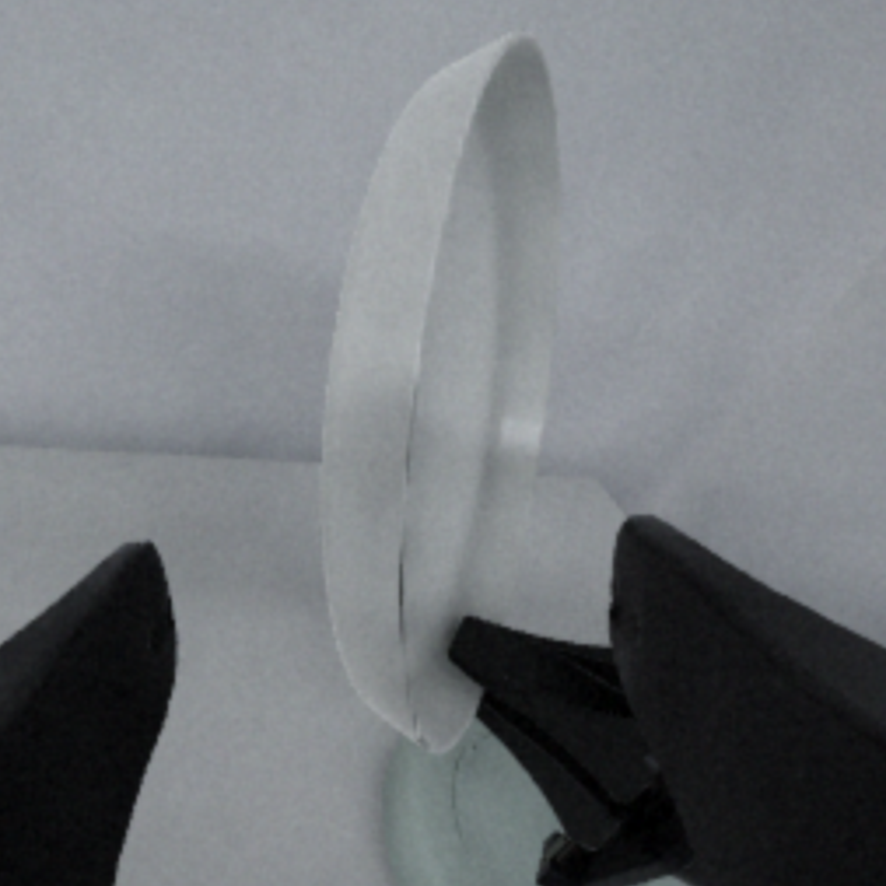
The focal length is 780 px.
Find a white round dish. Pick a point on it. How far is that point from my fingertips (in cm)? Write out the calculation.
Where the fingertips would meet: at (391, 583), depth ≈ 12.1 cm
White round dish: at (485, 194), depth ≈ 23.7 cm
Ahead = object depth - fingertip depth = 23.7 - 12.1 = 11.6 cm
Right of the fingertips ≈ 2.8 cm
Down from the fingertips ≈ -10.7 cm
Total distance = √(ahead² + right² + down²) = √(11.6² + 2.8² + (-10.7)²) = 16.0 cm
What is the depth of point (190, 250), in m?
0.435
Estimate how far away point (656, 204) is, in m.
0.558
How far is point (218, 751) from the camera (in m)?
0.392
